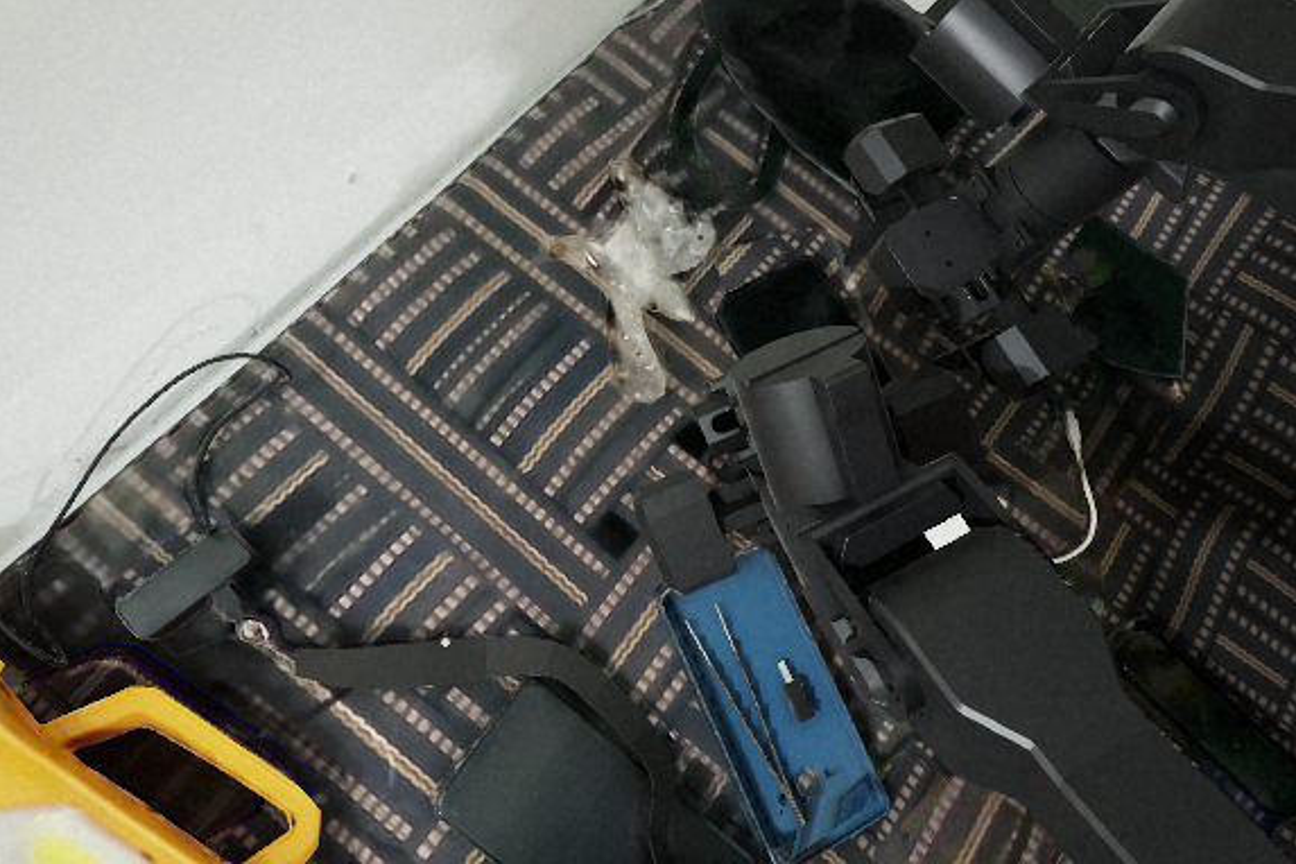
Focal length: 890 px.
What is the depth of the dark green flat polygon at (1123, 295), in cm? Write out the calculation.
Real size ≈ 7.0 cm
Opposite edges: (1083, 293), (1186, 299)
Size in pixels = sqrt((1186 - 1083)^2 + (299 - 293)^2) = 103 px
Depth = focal length * real size / size in pixels = 890 * 7.0 / 103 = 60.5 cm
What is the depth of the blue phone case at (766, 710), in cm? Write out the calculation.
Real size ≈ 7.9 cm
Opposite edges: (716, 735), (832, 680)
Size in pixels = sqrt((832 - 716)^2 + (735 - 680)^2) = 128 px
Depth = focal length * real size / size in pixels = 890 * 7.9 / 128 = 54.9 cm
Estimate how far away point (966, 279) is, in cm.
47.5
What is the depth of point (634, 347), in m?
0.574
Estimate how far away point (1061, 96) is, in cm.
40.6
